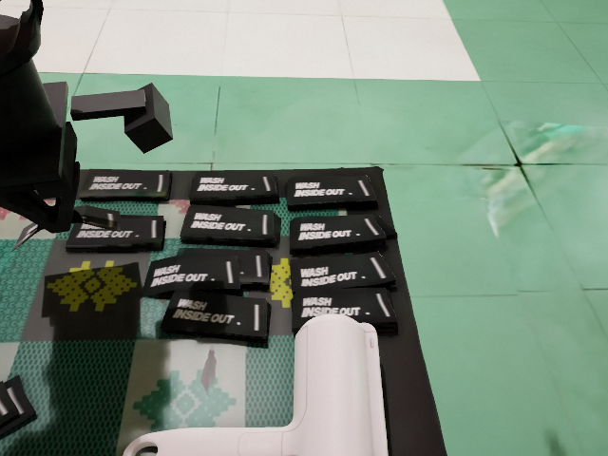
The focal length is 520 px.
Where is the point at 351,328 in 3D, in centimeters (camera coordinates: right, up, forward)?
(3.7, -7.8, 40.2)

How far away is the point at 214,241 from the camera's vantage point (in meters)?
0.518

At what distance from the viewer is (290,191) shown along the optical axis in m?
0.561

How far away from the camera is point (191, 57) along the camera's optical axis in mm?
1211

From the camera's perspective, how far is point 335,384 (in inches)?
14.52

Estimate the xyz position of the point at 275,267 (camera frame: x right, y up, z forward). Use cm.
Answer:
(-2.8, -3.9, 50.5)

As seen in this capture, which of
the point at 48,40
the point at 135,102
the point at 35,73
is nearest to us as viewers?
the point at 35,73

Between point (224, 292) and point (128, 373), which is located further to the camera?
point (224, 292)

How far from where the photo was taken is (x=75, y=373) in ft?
1.400

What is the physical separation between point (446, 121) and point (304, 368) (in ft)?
2.739

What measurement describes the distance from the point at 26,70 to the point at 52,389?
247 millimetres

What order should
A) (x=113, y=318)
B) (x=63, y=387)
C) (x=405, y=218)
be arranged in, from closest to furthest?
(x=63, y=387)
(x=113, y=318)
(x=405, y=218)

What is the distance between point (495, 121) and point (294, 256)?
765 millimetres

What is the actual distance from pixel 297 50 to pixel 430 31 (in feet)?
1.210

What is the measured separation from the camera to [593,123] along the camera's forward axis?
110.9 cm

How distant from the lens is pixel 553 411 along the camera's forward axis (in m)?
0.679

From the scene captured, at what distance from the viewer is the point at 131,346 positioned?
44.5 centimetres

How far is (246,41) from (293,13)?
0.189 meters

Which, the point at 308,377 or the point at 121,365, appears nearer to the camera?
the point at 308,377

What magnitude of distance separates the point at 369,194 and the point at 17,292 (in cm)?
35.4

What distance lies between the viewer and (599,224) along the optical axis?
2.980 ft

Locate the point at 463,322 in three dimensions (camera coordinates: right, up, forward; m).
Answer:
(0.238, -0.141, 0.765)

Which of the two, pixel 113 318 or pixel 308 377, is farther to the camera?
pixel 113 318
